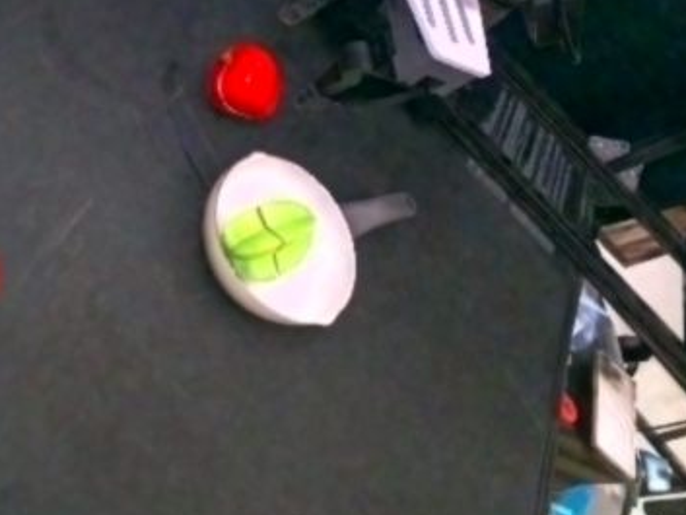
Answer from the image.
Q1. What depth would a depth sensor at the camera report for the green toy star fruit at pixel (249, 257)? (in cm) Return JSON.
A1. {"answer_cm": 41.0}

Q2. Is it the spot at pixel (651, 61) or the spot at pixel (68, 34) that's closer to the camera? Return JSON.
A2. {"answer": "spot at pixel (68, 34)"}

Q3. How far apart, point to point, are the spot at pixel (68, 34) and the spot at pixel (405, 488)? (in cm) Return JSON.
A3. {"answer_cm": 38.7}

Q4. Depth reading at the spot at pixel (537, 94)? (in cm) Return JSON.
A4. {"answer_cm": 81.9}

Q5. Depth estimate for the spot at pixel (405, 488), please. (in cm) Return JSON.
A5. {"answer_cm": 48.7}

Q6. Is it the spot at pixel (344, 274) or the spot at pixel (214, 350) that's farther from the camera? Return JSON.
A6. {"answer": "spot at pixel (344, 274)"}

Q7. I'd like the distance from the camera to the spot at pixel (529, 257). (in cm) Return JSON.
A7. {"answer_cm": 70.4}

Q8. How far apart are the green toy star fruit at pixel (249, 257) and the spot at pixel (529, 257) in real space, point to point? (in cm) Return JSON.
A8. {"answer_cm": 37.1}

